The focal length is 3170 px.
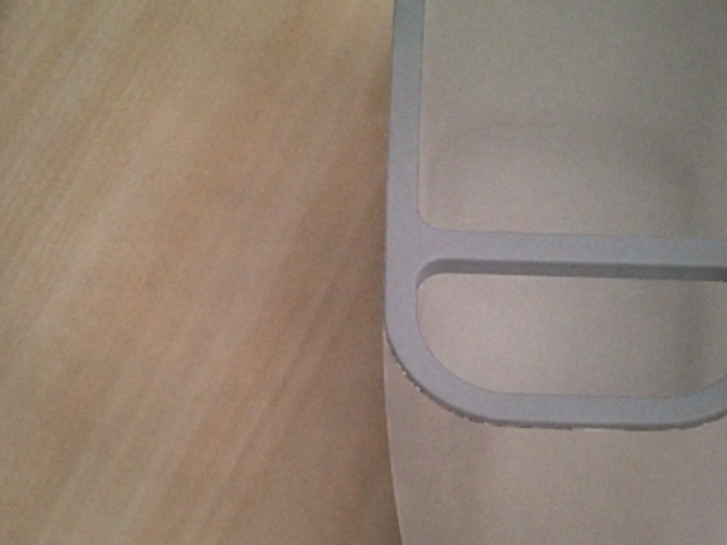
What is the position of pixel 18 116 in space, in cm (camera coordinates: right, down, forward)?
(-8.5, -3.8, 77.9)

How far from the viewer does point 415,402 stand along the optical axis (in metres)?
0.613

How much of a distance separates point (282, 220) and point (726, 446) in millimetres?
177

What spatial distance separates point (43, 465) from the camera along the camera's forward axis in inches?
28.54

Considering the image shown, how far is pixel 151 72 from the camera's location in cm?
78.6

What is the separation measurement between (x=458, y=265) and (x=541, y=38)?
0.444 feet

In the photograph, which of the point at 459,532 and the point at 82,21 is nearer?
the point at 459,532

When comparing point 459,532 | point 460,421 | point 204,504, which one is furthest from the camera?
point 204,504

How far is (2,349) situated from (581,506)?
0.173m

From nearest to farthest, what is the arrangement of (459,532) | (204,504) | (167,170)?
(459,532)
(204,504)
(167,170)

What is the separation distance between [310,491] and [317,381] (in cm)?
2.9

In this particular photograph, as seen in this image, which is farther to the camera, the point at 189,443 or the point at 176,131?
the point at 176,131

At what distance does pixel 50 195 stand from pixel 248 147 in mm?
50

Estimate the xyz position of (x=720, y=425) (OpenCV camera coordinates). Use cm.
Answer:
(6.8, 2.9, 60.6)

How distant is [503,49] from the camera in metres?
0.748

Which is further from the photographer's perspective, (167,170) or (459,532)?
(167,170)

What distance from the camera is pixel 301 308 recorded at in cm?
74.8

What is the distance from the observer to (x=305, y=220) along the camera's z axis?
2.499ft

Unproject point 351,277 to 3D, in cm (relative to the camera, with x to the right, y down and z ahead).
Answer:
(-0.3, 0.1, 75.3)

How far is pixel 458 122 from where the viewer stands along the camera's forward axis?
764 millimetres

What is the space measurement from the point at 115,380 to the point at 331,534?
0.213 ft

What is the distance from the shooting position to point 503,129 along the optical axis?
772 millimetres

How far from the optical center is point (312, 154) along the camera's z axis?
772 millimetres
